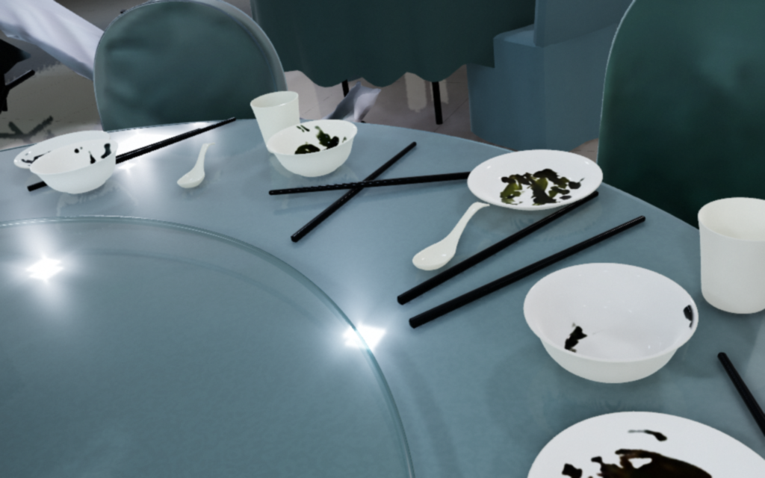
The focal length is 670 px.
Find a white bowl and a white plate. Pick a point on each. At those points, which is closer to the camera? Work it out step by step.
White bowl: pixel (641, 323), depth ≈ 50.9 cm
White plate: pixel (524, 175), depth ≈ 77.2 cm
Depths: 50.9 < 77.2
Answer: white bowl
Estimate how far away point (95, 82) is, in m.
1.38
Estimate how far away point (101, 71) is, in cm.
136.5
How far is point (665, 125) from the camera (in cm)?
103.3
